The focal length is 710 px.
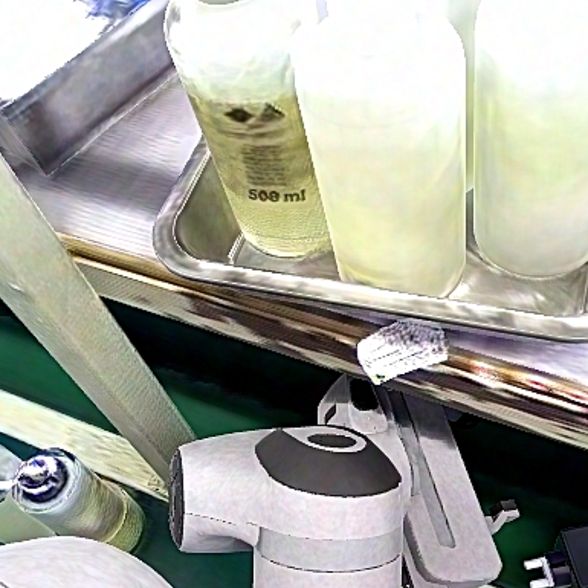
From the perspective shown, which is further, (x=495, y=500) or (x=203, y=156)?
(x=495, y=500)

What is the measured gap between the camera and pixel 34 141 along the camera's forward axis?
50.6 cm

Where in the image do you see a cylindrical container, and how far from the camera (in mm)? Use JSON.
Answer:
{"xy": [45, 497], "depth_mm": 649}

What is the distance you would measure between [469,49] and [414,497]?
0.34 m

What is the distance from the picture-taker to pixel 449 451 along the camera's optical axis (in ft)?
1.95

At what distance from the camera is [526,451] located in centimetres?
74.7

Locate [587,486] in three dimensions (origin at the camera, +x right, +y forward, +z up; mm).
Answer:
(304, 711, -200)

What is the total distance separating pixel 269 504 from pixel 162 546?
39.7 cm

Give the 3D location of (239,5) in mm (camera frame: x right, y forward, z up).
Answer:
(-23, 323, 125)

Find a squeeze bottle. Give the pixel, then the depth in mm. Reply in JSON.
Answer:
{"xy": [356, 115], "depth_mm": 287}

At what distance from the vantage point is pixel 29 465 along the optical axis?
645 millimetres

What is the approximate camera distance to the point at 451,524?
54.9 cm

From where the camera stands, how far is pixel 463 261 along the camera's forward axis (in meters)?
0.39

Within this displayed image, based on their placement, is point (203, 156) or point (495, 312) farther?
point (203, 156)

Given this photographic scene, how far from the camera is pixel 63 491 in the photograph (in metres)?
0.66

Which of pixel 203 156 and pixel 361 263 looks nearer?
pixel 361 263

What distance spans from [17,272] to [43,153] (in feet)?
0.35

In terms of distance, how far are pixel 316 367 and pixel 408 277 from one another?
511 millimetres

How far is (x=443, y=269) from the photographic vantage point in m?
0.37
